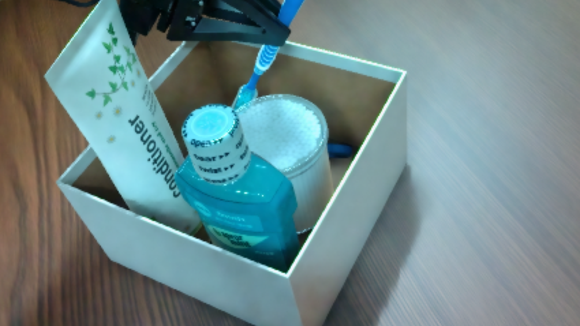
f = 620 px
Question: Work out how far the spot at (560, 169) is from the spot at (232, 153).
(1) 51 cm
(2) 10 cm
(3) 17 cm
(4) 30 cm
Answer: (4)

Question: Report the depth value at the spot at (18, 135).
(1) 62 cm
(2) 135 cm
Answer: (1)

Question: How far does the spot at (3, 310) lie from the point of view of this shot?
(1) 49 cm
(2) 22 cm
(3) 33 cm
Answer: (1)

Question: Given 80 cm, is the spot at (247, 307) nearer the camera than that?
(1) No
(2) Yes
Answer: (2)

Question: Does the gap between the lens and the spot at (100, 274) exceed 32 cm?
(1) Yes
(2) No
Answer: (1)

